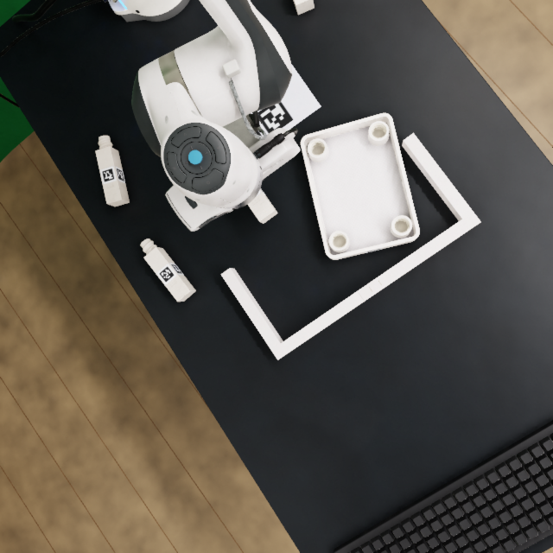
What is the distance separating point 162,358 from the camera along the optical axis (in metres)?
1.65

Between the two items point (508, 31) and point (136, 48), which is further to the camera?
point (508, 31)

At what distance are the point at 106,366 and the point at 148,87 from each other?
1.35 meters

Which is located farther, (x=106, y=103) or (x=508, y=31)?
(x=508, y=31)

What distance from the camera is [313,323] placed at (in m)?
0.80

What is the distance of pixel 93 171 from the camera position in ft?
2.98

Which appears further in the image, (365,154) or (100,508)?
(100,508)

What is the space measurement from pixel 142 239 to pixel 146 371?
889 mm

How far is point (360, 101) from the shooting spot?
2.695 ft

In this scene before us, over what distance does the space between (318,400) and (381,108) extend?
1.632 feet

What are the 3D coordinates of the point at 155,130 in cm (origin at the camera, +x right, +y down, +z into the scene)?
(-13.3, -15.9, 53.7)

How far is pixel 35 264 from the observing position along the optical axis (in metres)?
1.75

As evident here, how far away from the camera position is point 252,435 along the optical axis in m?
0.84

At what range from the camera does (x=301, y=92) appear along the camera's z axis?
0.84 metres

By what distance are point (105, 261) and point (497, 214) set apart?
1319 mm

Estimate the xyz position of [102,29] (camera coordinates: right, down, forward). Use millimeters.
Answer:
(-324, -459, 914)

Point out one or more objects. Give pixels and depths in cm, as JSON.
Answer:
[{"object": "white rectangular slab", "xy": [335, 162], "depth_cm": 82.0}, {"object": "white block", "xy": [114, 179], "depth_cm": 86.7}]

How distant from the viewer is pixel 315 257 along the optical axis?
2.718ft
